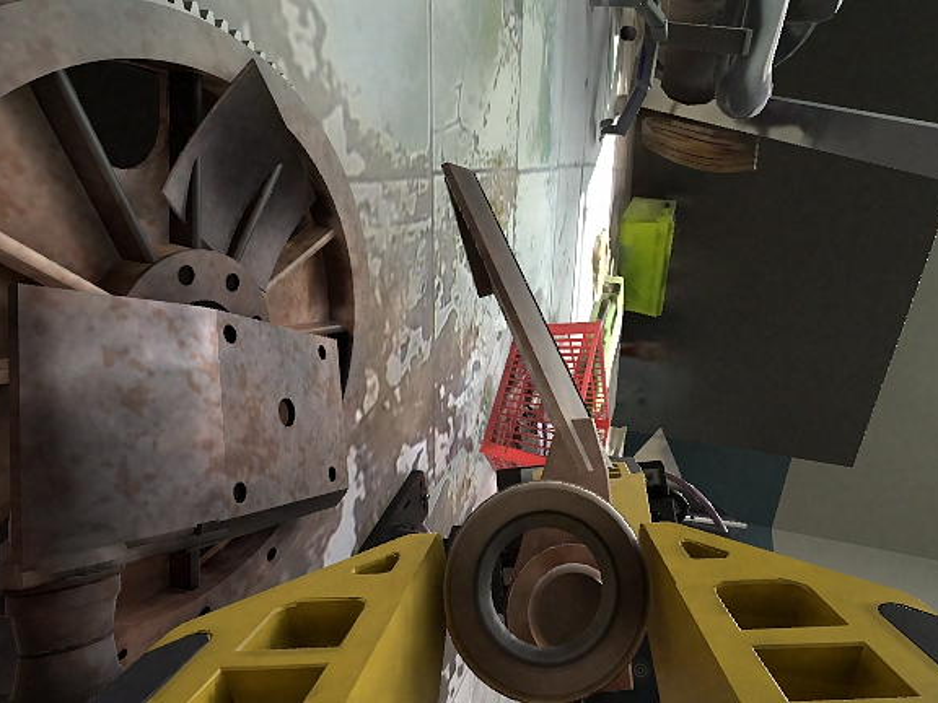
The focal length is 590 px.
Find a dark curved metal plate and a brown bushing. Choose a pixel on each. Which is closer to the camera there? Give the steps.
Dark curved metal plate: at (228, 148), depth ≈ 29.6 cm
Brown bushing: at (570, 668), depth ≈ 7.9 cm
Compare the depths: 7.9 < 29.6
Closer: brown bushing
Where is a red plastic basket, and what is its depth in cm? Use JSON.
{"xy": [497, 454], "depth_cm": 87.5}
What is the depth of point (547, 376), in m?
0.20
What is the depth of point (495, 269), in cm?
21.6
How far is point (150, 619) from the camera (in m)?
0.28
